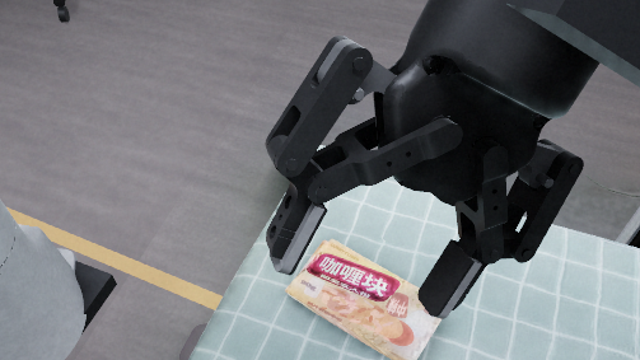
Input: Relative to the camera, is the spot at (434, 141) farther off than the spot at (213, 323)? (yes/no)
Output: no
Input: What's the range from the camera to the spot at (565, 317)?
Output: 0.591 meters
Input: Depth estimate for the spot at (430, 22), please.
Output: 0.232 meters
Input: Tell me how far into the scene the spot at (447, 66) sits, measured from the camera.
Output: 0.232 meters
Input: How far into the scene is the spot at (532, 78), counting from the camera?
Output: 0.216 meters
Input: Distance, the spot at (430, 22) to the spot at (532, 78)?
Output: 0.046 meters
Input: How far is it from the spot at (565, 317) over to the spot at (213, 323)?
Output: 0.367 meters
